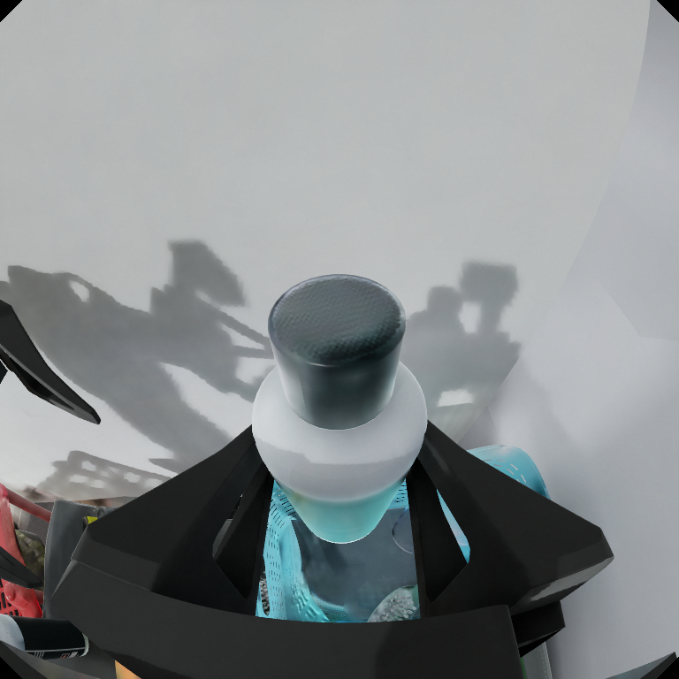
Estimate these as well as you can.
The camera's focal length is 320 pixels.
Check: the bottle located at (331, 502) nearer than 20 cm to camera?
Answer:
Yes.
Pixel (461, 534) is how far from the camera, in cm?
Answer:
Roughly 28.9 cm from the viewpoint.
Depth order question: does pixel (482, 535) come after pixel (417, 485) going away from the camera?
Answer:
No.
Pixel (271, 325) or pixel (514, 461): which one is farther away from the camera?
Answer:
pixel (514, 461)
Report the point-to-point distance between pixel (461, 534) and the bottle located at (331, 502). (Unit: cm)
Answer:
approx 30.2 cm
